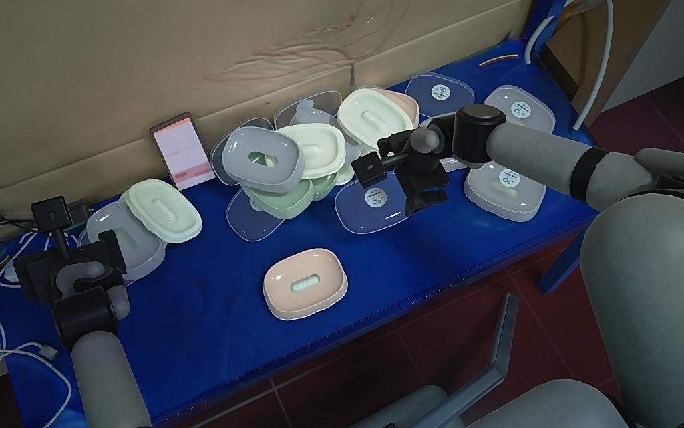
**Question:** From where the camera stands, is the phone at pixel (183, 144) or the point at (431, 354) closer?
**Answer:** phone at pixel (183, 144)

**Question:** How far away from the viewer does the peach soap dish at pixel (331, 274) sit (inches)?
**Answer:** 40.9

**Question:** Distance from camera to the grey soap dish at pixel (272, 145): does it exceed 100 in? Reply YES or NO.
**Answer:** NO

